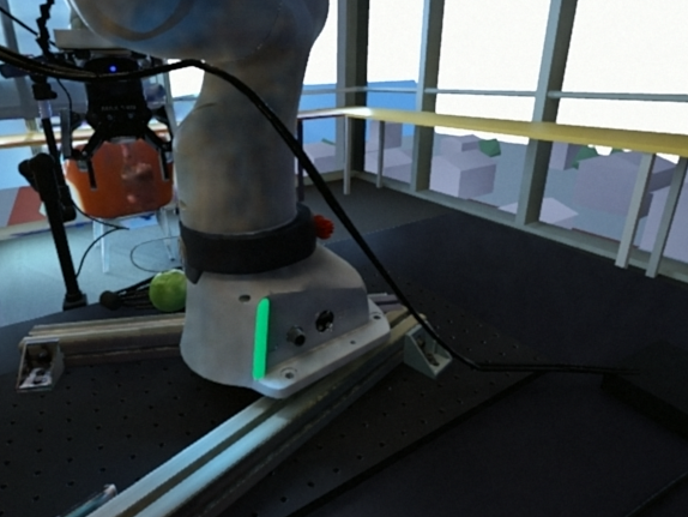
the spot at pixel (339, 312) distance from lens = 41.5 cm.
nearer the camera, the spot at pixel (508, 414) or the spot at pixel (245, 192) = The spot at pixel (245, 192).
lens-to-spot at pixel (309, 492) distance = 35.7 cm.
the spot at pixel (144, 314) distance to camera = 57.8 cm.
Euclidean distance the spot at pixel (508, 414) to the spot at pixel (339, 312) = 20.4 cm.
